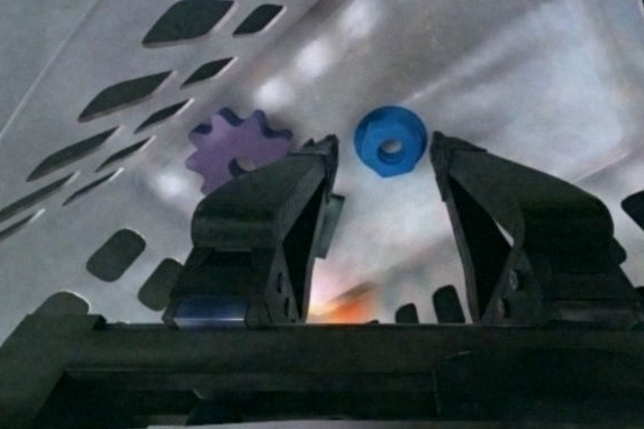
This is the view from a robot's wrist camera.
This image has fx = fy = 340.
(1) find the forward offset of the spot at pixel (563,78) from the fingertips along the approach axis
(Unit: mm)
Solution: Estimated 15 mm.
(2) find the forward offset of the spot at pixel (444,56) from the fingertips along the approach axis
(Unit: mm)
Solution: Estimated 16 mm.
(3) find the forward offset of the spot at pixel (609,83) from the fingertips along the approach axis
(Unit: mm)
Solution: Estimated 15 mm.
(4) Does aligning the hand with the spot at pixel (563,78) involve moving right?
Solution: Yes
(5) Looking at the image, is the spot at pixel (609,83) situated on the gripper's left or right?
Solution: Should be right.
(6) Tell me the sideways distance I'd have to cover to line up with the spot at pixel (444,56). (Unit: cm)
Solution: Estimate: 2.4 cm right.
